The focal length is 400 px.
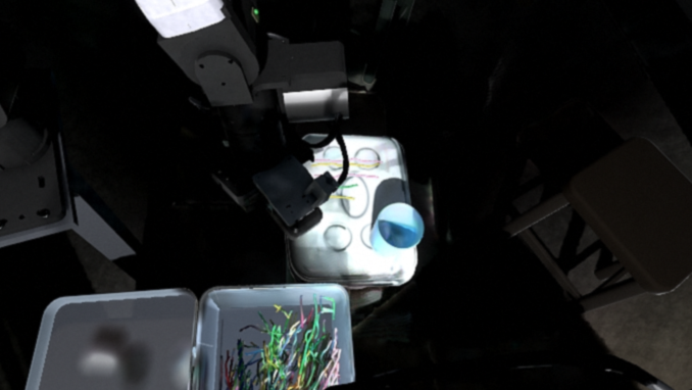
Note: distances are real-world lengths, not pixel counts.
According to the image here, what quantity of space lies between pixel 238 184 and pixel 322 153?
0.309 metres

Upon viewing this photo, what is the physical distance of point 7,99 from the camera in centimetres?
33.5

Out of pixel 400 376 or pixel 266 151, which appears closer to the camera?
pixel 400 376

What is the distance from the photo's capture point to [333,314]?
0.568m

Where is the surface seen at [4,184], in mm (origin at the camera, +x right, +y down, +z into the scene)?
(-346, -11, 403)

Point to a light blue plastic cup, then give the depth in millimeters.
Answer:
(403, 220), 648 millimeters

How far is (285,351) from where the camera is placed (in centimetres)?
54.2

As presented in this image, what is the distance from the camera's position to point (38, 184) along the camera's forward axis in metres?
0.409

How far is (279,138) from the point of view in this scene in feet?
1.355

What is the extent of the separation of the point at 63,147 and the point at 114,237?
0.239 meters

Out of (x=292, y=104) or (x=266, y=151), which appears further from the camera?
(x=266, y=151)

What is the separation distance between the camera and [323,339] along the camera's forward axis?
55.8 centimetres

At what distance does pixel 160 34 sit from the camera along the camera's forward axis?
0.281 m

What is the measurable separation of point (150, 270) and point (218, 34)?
680mm

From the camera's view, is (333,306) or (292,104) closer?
(292,104)

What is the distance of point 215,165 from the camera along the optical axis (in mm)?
444

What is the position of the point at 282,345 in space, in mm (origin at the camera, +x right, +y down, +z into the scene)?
(-87, 204, 540)

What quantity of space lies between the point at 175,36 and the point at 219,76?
4.1cm
